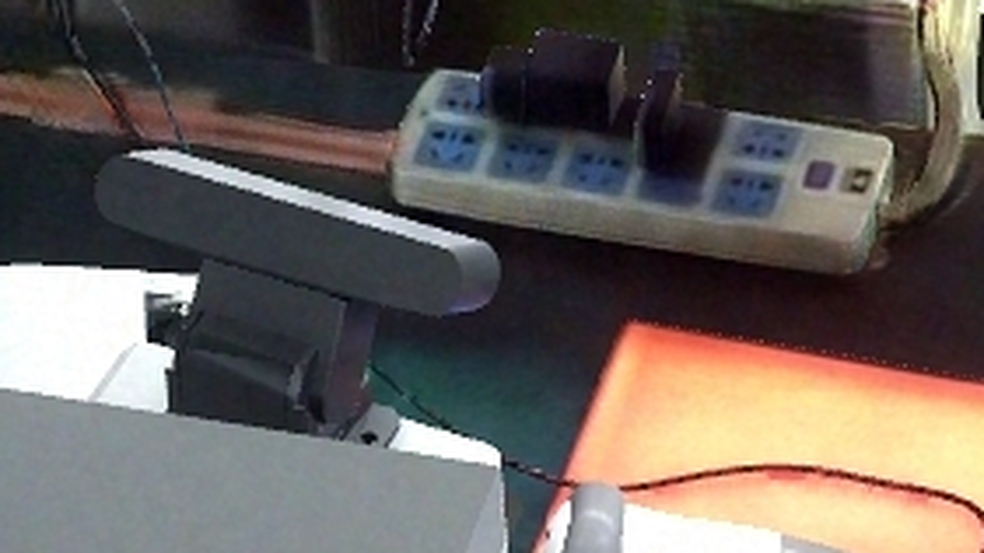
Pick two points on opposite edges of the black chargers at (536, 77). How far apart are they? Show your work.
True span ≈ 7.8 cm
Edges: (483, 71), (622, 87)
Apparent span = sqrt((622 - 483)^2 + (87 - 71)^2) = 140 px
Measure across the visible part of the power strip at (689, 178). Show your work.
True span ≈ 27.2 cm
Edges: (396, 133), (874, 207)
Apparent span = sqrt((874 - 396)^2 + (207 - 133)^2) = 484 px
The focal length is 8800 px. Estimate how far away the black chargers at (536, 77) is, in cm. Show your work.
Depth = focal length * true span / apparent span = 8800 * 7.8 / 140 = 490.3 cm
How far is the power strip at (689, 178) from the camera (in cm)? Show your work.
Depth = focal length * true span / apparent span = 8800 * 27.2 / 484 = 494.5 cm
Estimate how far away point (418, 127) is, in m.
4.872
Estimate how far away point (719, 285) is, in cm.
481.9
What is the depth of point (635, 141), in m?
4.827
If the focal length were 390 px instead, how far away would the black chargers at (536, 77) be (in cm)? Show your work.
Depth = focal length * true span / apparent span = 390 * 7.8 / 140 = 21.7 cm
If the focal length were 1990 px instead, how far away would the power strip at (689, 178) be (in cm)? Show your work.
Depth = focal length * true span / apparent span = 1990 * 27.2 / 484 = 111.8 cm
